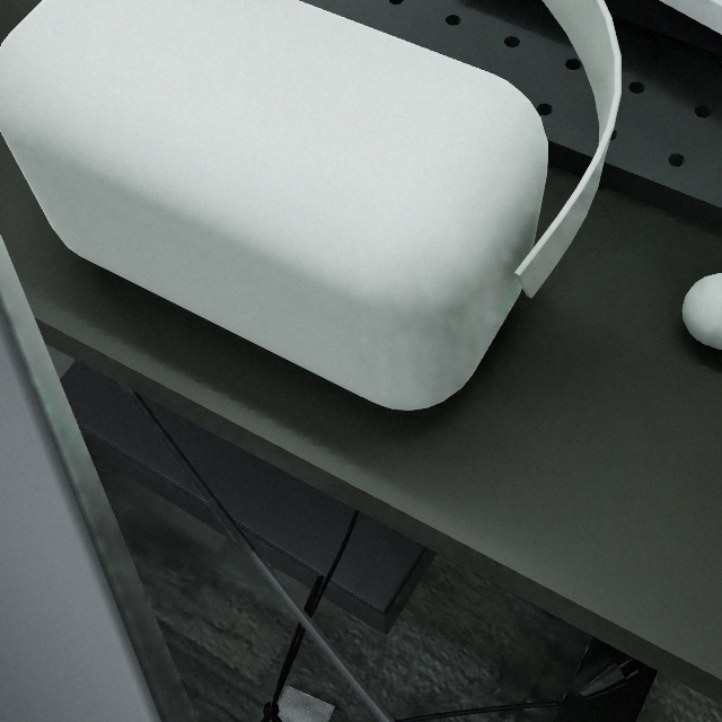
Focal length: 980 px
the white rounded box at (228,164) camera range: 0.25 m
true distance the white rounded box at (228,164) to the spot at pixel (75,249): 0.10 m
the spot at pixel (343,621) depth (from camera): 1.16 m
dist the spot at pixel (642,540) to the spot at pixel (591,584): 0.02 m
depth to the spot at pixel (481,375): 0.32 m
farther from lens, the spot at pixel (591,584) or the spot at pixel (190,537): the spot at pixel (190,537)
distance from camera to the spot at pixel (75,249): 0.33 m
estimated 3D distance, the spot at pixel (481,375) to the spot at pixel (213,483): 0.76 m
